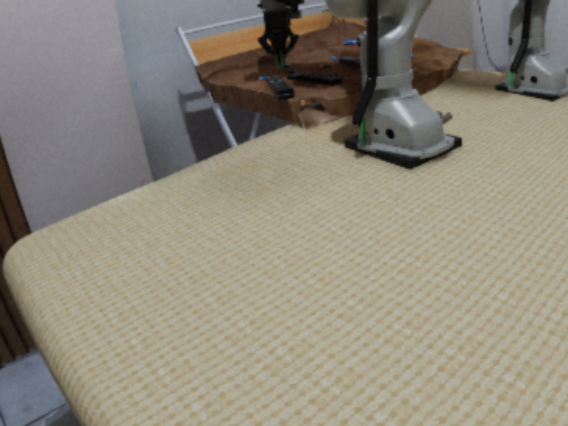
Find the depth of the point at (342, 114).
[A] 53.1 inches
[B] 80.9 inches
A
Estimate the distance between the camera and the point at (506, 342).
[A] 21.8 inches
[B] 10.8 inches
A
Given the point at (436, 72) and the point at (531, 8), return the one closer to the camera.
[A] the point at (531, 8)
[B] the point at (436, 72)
A
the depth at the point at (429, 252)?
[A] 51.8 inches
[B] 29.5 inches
B
